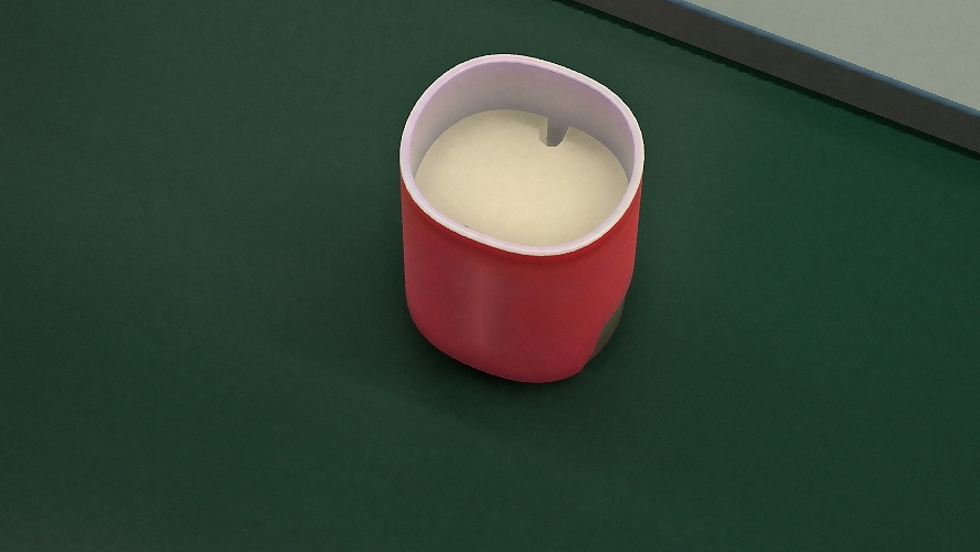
Q1. Depth reading at the red case at [547, 233]? [m] Tell me briefly.
A1. Roughly 0.40 m.

Q2. How wide is the red case at [547, 233], so I know how far to open the claw? [m] Tell me briefly.
A2. Maybe 0.03 m.

